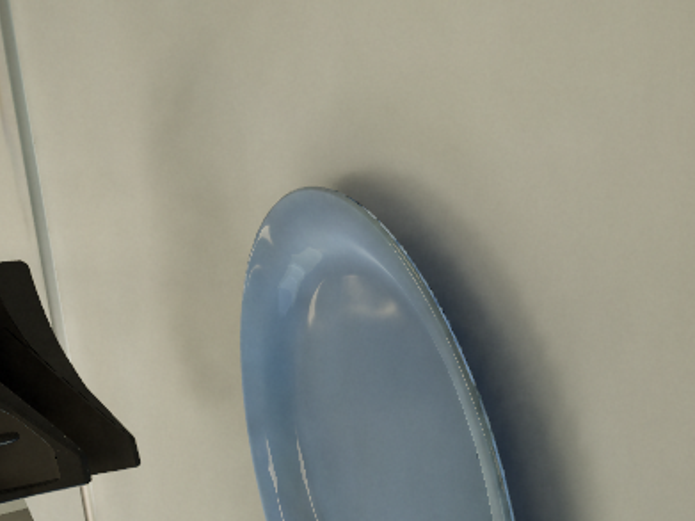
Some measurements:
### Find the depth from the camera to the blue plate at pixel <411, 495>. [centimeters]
25.2 centimeters

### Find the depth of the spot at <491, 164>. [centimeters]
19.8 centimeters

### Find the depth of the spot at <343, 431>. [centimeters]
28.9 centimeters

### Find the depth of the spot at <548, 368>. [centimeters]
18.9 centimeters

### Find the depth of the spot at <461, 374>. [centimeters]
19.3 centimeters

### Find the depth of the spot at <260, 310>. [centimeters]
31.6 centimeters

